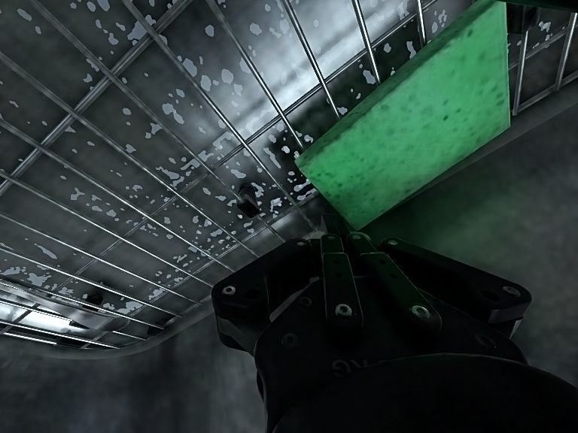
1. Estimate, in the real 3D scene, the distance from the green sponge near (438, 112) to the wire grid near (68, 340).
36.1 centimeters
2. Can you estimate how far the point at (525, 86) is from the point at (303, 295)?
22.0 centimeters
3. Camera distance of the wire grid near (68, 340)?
21.1 centimeters
